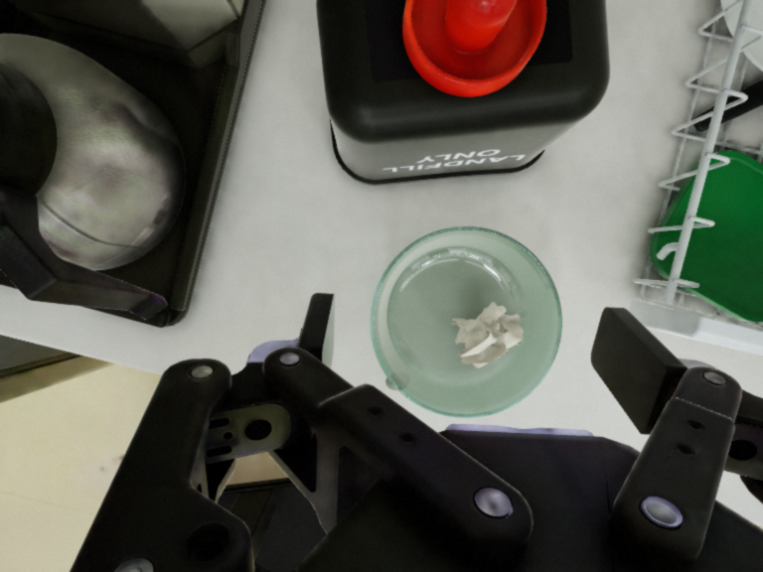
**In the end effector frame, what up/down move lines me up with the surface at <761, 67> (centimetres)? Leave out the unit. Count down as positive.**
-7.7

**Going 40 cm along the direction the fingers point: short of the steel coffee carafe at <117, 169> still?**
no

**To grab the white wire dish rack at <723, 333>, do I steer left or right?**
right

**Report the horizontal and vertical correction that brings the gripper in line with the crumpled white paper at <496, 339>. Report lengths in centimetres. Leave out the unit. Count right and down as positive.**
[6.6, 12.2]

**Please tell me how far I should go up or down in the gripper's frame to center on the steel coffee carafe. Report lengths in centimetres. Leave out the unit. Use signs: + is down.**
-1.4

